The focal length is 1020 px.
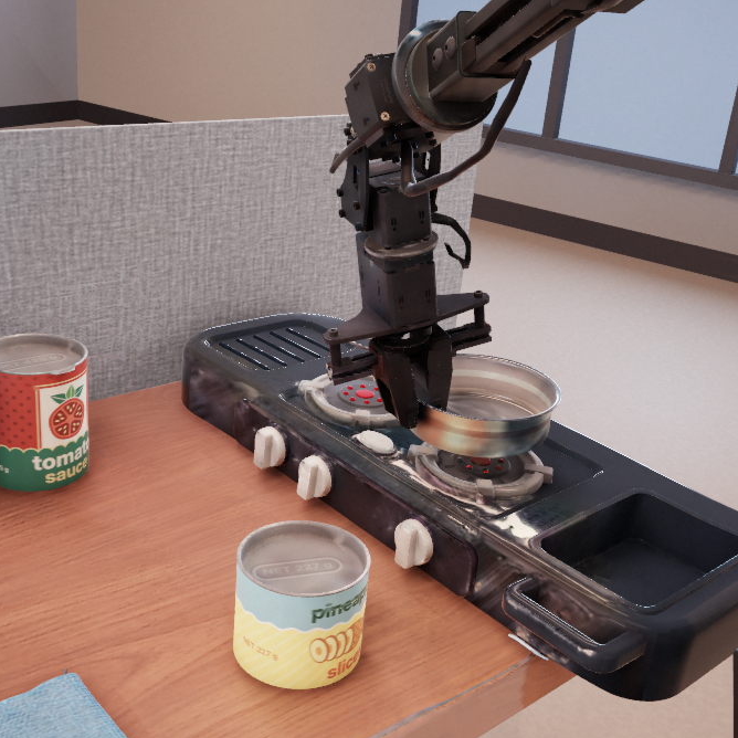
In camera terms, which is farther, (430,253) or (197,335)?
(197,335)

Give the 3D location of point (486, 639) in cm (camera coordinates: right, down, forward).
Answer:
(6.3, 14.5, 54.6)

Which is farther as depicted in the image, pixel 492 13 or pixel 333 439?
pixel 333 439

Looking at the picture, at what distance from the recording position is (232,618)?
0.543 m

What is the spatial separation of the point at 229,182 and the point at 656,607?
0.460 metres

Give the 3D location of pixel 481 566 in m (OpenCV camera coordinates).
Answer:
(0.062, 0.108, 0.561)

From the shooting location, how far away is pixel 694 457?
2.404 meters

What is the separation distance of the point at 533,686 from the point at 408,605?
0.079 meters

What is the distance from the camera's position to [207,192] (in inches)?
30.72

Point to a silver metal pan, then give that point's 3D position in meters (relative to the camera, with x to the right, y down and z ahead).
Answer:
(515, 409), at (0.093, 0.026, 0.648)

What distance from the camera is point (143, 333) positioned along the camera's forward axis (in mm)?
786

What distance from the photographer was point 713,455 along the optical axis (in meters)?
2.425

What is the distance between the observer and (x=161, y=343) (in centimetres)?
80.1

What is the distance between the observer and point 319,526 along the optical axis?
53.1 cm

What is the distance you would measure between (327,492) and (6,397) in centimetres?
20.2

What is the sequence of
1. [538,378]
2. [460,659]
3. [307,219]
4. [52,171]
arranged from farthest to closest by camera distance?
[307,219] → [52,171] → [538,378] → [460,659]

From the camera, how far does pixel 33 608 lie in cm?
53.6

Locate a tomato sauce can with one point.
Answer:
[38,445]

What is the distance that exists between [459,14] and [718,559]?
35.2 cm
